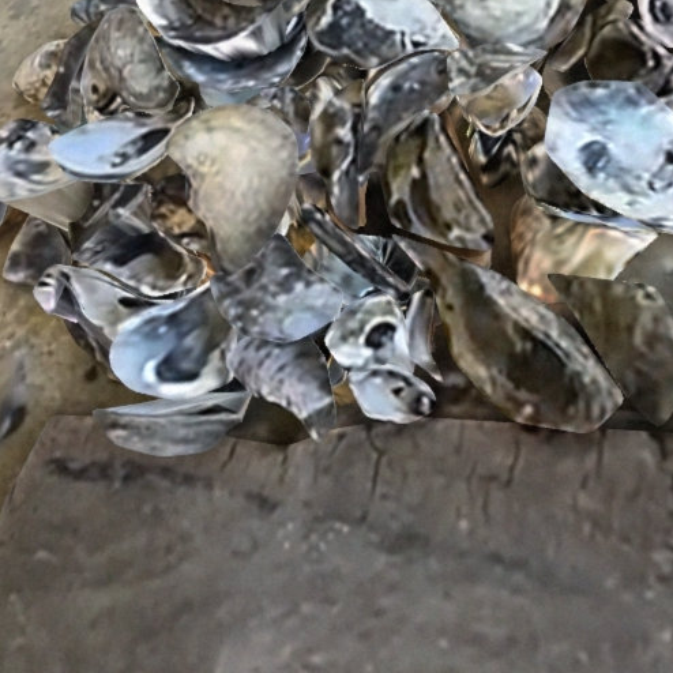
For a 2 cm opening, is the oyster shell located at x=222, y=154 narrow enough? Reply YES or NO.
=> NO.
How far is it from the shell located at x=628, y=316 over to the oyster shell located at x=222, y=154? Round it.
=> 13 cm.
